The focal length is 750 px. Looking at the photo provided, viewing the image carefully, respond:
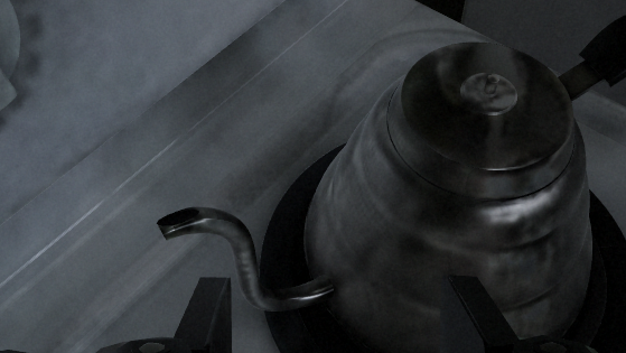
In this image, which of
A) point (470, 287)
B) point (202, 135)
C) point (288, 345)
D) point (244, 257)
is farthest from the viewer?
point (202, 135)

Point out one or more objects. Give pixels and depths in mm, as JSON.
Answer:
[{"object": "silver gooseneck kettle", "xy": [447, 223], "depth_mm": 287}]

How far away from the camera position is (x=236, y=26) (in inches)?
12.51

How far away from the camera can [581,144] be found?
304 millimetres

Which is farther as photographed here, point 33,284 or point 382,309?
point 33,284

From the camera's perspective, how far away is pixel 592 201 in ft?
1.336

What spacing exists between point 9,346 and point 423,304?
7.81 inches

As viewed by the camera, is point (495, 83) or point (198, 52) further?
point (198, 52)

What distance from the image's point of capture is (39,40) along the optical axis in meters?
0.254

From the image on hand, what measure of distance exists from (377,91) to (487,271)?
192mm

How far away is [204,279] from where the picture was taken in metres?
0.147

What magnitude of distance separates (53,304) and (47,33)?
6.50 inches

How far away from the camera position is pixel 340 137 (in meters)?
0.442

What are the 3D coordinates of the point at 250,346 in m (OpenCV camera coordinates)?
(-0.030, 0.083, 0.363)

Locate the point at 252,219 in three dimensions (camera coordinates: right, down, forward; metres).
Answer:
(-0.033, 0.023, 0.408)

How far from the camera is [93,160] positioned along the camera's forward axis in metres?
0.376

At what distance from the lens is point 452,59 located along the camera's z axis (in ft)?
0.990

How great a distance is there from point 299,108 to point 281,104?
11mm
